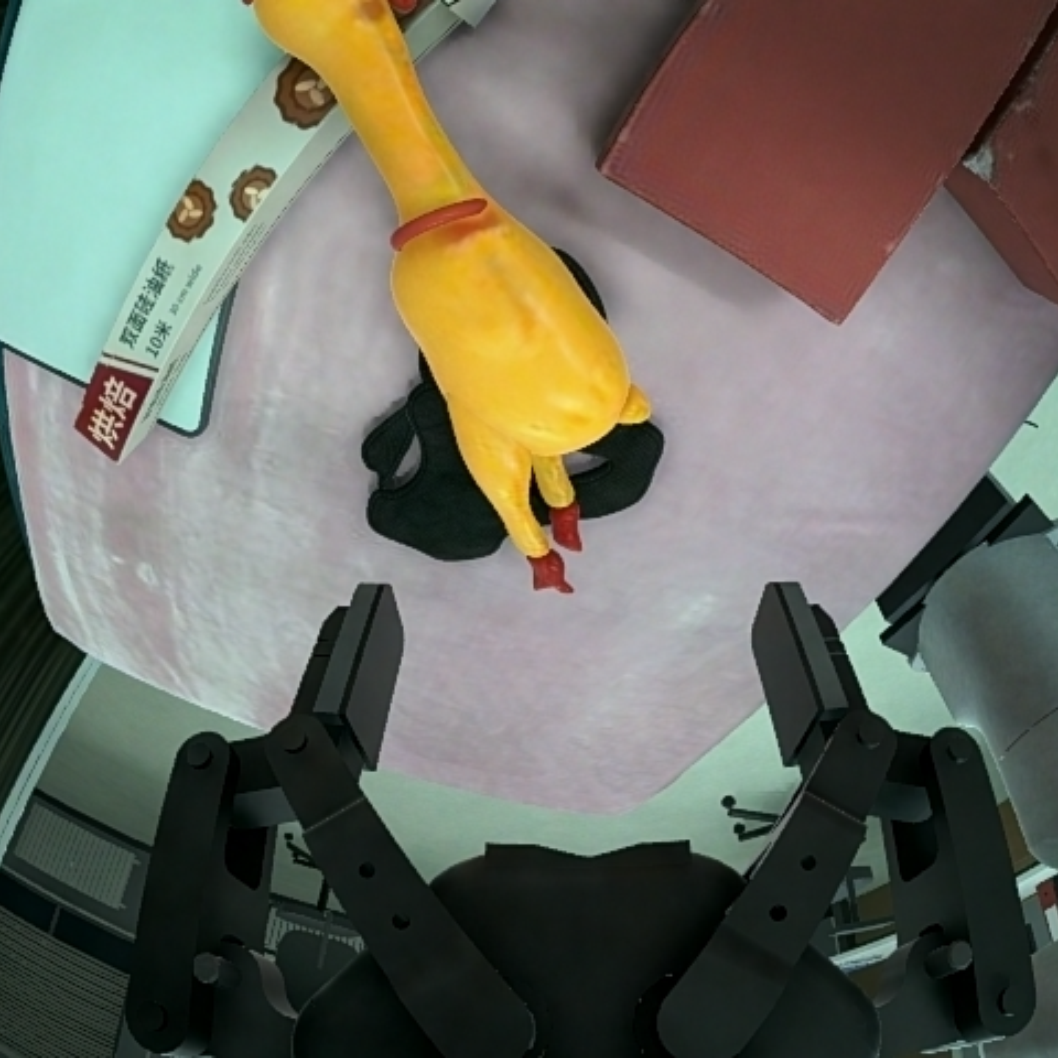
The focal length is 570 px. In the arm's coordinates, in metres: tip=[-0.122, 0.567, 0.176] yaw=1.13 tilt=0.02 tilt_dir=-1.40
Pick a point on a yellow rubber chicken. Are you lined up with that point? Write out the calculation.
Yellow rubber chicken: pixel (450, 254)
Spot straight below the gripper: (579, 401)
Error right in the image: about -0.047 m
Error up in the image: about 0.057 m
Image right, in the arm's axes = (cos(yaw), sin(yaw)) = (cos(1.13), sin(1.13)) = (0.427, 0.904)
Image up, in the arm's axes = (-sin(yaw), cos(yaw)) = (-0.904, 0.427)
Move = error right * image right + error up * image up = -0.047 * (0.427, 0.904) + 0.057 * (-0.904, 0.427) = (-0.072, -0.018) m
Target = tip + move = (-0.122, 0.567) + (-0.072, -0.018) = (-0.194, 0.549) m
Distance to move = sqrt((-0.072)^2 + (-0.018)^2) = 0.074 m
Lined up (within 0.02 m)? 0.074 >= 0.02, so no
